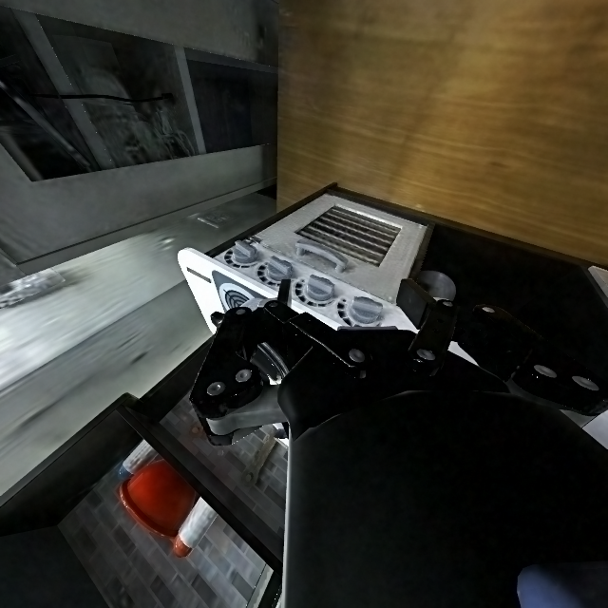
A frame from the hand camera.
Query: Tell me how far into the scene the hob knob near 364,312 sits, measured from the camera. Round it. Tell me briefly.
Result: 26 cm, roughly.
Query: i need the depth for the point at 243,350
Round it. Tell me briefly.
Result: Roughly 9 cm.
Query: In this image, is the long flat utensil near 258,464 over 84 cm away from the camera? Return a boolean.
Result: false
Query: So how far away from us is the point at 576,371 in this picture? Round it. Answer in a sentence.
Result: It's about 7 cm away.
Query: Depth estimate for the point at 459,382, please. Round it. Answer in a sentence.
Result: The depth is 7 cm.
